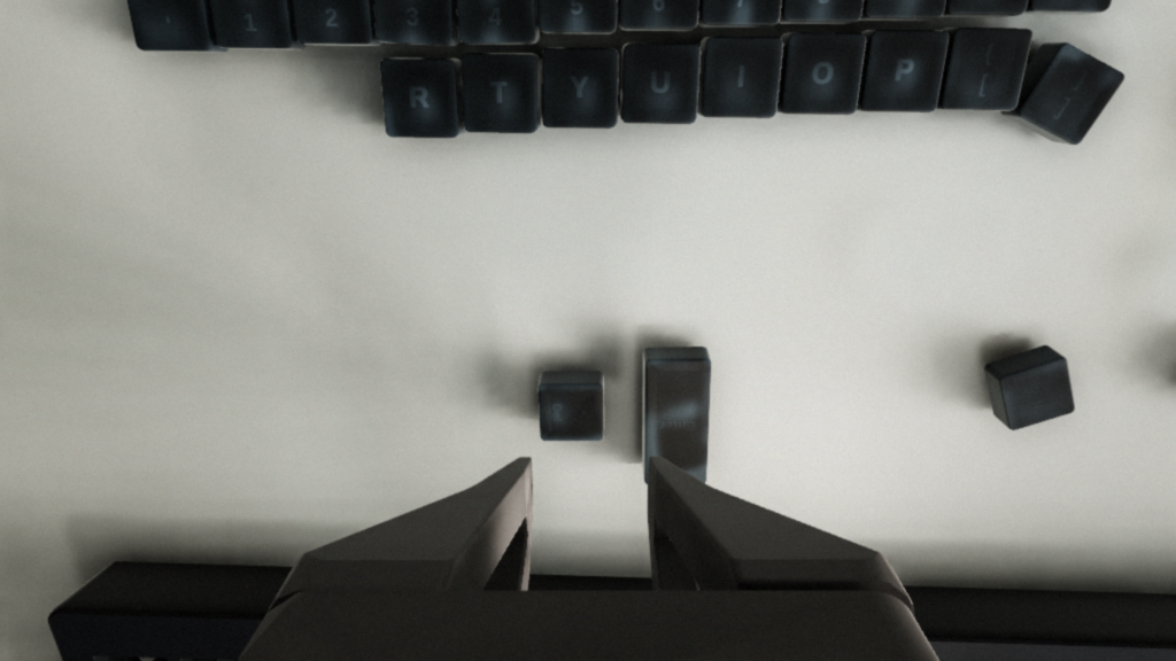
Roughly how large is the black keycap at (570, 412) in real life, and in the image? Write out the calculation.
Real size ≈ 1.7 cm
Edges: (570, 370), (570, 440)
Size in pixels = 440 − 370 = 70 px
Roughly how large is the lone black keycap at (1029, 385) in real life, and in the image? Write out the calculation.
Real size ≈ 1.7 cm
Edges: (1020, 353), (1041, 422)
Size in pixels = √((1041 − 1020)² + (422 − 353)²) = 72 px
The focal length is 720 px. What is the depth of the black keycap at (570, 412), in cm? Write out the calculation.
Depth = focal length × real size ÷ size in pixels = 720 × 1.7 ÷ 70 = 17.5 cm
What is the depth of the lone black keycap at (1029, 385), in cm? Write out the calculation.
Depth = focal length × real size ÷ size in pixels = 720 × 1.7 ÷ 72 = 17.0 cm
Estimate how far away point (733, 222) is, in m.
0.17
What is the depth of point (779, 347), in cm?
17.8
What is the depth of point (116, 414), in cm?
18.8
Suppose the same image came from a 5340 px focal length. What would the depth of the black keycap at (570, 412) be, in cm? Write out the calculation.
Depth = focal length × real size ÷ size in pixels = 5340 × 1.7 ÷ 70 = 129.7 cm
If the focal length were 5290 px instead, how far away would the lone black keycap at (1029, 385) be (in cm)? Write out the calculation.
Depth = focal length × real size ÷ size in pixels = 5290 × 1.7 ÷ 72 = 124.9 cm
